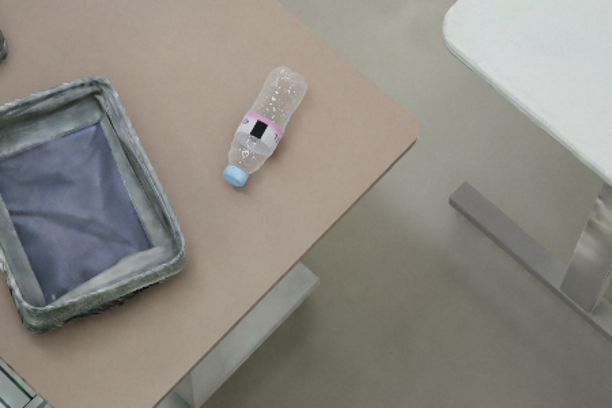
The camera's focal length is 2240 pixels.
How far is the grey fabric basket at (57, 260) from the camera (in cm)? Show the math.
Real span ≈ 29.6 cm
Edge pixels: (28, 95), (114, 308)
Span in pixels = √((114 − 28)² + (308 − 95)²) = 230 px
Distance = focal length × real span ÷ span in pixels = 2240 × 29.6 ÷ 230 = 288.3 cm
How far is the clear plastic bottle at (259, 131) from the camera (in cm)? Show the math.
Real span ≈ 14.7 cm
Edge pixels: (239, 168), (293, 72)
Span in pixels = √((293 − 239)² + (168 − 72)²) = 110 px
Distance = focal length × real span ÷ span in pixels = 2240 × 14.7 ÷ 110 = 299.3 cm
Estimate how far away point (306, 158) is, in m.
2.934
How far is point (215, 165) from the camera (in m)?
2.934
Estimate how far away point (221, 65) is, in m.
2.989
